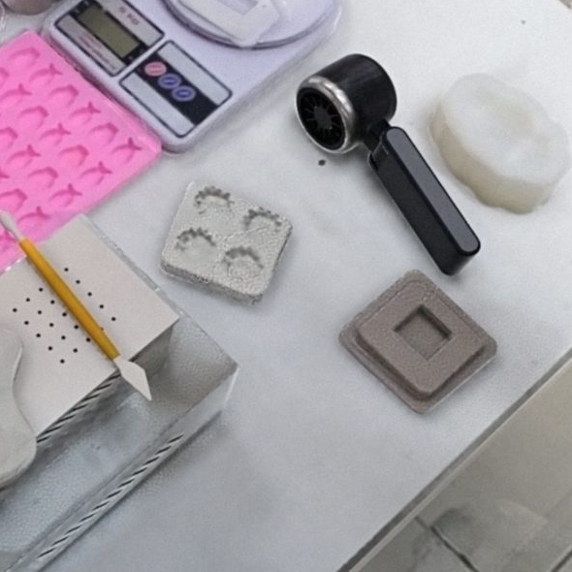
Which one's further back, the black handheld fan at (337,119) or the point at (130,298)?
the black handheld fan at (337,119)
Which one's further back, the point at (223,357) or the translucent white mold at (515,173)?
the translucent white mold at (515,173)
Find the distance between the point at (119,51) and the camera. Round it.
roughly 99 centimeters
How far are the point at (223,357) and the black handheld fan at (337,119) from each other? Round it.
roughly 23 centimeters
